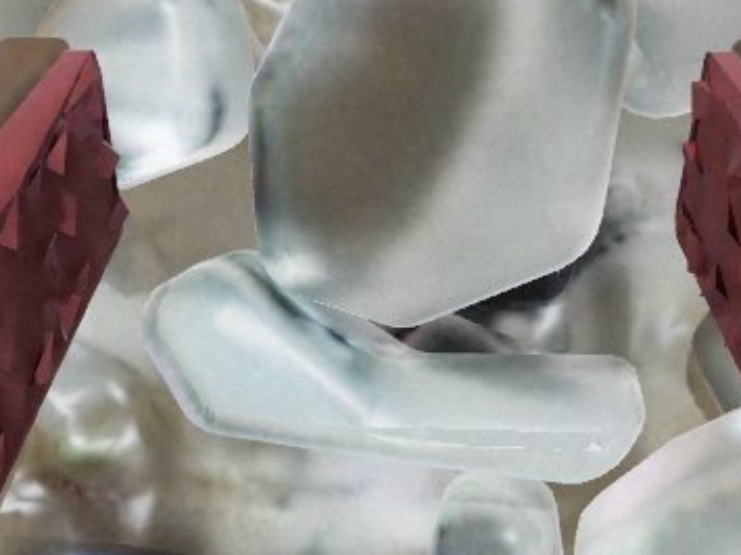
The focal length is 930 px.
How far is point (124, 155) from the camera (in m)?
0.094
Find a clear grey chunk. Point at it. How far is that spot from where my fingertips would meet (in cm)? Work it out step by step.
Where the fingertips would meet: at (398, 143), depth ≈ 7.4 cm
Clear grey chunk: at (479, 130), depth ≈ 7.7 cm
Forward = object depth − fingertip depth = 7.7 − 7.4 = 0.3 cm
Right of the fingertips ≈ 0.7 cm
Down from the fingertips ≈ -0.1 cm
Total distance = √(forward² + right² + down²) = √(0.3² + 0.7² + (-0.1)²) = 0.8 cm
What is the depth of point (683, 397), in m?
0.121
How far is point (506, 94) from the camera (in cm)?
7.6
